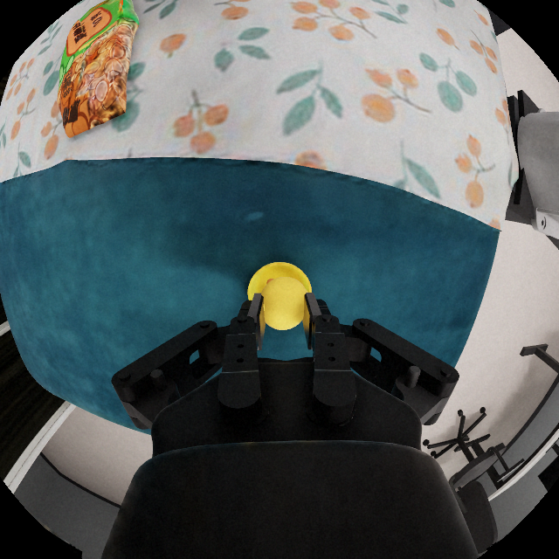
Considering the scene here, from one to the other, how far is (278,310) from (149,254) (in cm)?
12.5

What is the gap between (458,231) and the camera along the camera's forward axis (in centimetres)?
17.7

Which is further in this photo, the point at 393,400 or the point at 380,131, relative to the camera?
the point at 380,131

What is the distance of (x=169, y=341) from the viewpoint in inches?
3.72

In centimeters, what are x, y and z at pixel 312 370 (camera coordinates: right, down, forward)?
(1.2, 3.3, 8.0)

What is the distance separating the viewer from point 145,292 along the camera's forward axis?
193 mm

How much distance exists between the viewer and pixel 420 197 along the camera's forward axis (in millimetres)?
169

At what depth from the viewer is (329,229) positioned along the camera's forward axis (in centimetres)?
17.8

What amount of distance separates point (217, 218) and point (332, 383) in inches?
5.94

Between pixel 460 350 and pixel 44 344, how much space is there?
575 mm

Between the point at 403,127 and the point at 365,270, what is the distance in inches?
5.10

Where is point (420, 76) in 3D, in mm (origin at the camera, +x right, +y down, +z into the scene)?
(128, -185, 130)

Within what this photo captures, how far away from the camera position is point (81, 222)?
0.171 meters

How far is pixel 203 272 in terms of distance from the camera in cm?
18.8

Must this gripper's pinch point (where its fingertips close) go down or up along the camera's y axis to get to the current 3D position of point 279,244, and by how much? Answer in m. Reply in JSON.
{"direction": "up", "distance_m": 0.047}

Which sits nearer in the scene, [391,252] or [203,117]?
[203,117]

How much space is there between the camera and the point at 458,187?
0.162 m

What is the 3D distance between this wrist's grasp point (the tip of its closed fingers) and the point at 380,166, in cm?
13.4

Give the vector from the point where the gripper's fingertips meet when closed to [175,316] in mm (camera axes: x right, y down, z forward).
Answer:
(-99, 14, 46)

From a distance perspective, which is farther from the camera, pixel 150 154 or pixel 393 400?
pixel 150 154

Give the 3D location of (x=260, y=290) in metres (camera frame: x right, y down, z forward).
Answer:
(-0.015, 0.009, 0.189)

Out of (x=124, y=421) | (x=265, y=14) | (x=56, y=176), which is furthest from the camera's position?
(x=124, y=421)

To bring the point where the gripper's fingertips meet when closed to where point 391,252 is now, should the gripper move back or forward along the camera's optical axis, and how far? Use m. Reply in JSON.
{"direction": "forward", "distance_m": 0.030}

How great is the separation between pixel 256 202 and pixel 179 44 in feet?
0.571

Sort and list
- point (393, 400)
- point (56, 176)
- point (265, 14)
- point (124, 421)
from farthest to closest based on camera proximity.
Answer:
1. point (124, 421)
2. point (56, 176)
3. point (265, 14)
4. point (393, 400)

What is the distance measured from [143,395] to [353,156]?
0.640 ft

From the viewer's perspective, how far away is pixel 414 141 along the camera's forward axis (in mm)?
152
